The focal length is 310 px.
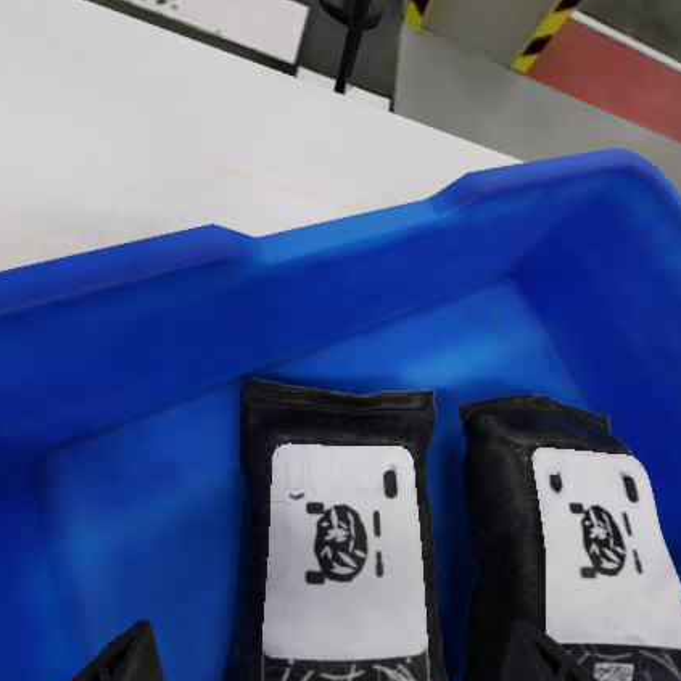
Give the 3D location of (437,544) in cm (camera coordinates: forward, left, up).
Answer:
(15.0, -4.5, -9.5)

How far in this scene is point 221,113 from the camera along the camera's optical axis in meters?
0.186

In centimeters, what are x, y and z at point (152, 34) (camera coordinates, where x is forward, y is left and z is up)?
(18.8, 12.1, 19.6)

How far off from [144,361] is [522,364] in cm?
19.9

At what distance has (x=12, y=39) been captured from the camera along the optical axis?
161mm

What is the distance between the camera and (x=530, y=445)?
0.128m

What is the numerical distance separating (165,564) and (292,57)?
172.4 cm

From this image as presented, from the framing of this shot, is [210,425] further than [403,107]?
No

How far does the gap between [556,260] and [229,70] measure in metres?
0.240

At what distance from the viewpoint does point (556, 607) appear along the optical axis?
11.1cm

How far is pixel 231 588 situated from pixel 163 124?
0.776 ft

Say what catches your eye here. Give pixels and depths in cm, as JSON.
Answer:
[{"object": "black packet", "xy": [363, 614], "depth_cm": 10.5}]

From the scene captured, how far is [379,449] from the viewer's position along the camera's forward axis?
12.0 centimetres

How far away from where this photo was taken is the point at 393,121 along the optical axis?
0.742ft

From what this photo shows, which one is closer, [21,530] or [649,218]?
[21,530]

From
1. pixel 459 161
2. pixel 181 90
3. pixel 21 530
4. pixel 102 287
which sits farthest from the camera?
pixel 459 161

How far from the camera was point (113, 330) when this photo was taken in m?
0.081

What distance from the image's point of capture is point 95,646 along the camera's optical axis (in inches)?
4.26
